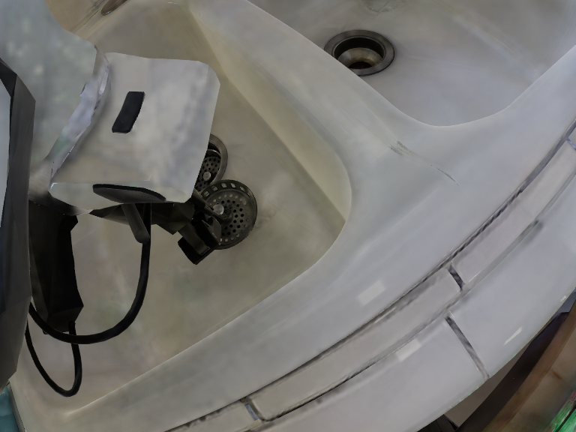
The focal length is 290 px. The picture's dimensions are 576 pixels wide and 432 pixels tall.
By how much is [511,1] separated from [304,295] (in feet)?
1.642

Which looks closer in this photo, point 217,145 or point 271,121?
point 271,121

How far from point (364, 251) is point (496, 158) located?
0.083 metres

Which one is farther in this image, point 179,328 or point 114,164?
point 179,328

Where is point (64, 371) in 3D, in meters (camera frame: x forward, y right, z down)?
(0.224, -0.246, 0.171)

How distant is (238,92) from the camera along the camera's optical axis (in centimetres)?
41.7

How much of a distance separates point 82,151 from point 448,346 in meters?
0.175

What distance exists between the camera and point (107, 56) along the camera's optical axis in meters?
0.113

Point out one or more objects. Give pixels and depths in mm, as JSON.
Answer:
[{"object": "sink strainer", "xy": [234, 226], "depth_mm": 330}]

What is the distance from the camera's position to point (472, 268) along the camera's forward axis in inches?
4.36

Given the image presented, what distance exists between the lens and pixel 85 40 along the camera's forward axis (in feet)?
0.318

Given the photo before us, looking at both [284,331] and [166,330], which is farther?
[166,330]

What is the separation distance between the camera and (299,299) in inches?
5.10

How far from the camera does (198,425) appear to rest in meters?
0.121

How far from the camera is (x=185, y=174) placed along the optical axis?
10.9 centimetres

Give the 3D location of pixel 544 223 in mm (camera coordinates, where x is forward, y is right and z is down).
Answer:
(104, 125, 3)

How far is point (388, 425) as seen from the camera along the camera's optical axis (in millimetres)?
99

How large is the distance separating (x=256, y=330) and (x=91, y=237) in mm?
419
